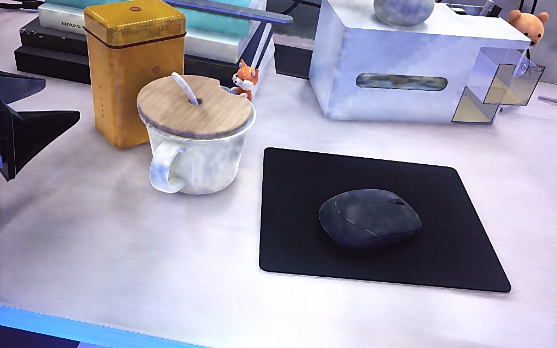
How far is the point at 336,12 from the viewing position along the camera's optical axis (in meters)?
0.58

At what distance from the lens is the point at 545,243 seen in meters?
0.48

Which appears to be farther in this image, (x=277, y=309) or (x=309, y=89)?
(x=309, y=89)

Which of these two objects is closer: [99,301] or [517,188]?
[99,301]

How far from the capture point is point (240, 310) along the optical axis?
376 millimetres

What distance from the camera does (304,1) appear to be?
746 mm

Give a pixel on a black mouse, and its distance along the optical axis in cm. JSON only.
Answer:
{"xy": [346, 224], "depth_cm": 42.3}

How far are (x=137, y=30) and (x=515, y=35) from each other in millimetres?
437

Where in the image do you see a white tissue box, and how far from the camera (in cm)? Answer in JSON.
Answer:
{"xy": [402, 87], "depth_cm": 60.7}

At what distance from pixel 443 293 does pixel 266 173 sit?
0.20 metres

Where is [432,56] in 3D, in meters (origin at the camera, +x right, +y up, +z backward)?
(0.179, 0.137, -0.584)

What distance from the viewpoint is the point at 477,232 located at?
1.575ft

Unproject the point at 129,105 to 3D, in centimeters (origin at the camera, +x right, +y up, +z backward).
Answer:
(-14.6, 6.7, -49.1)

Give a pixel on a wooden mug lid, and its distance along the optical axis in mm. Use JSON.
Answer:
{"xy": [187, 121], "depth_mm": 428}

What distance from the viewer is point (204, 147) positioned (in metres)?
0.43

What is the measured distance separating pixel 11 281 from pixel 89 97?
0.908 feet

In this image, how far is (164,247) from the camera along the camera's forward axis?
1.367 feet

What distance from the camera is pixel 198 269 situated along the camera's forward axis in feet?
1.32

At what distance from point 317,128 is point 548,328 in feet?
1.04

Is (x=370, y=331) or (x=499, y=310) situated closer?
(x=370, y=331)
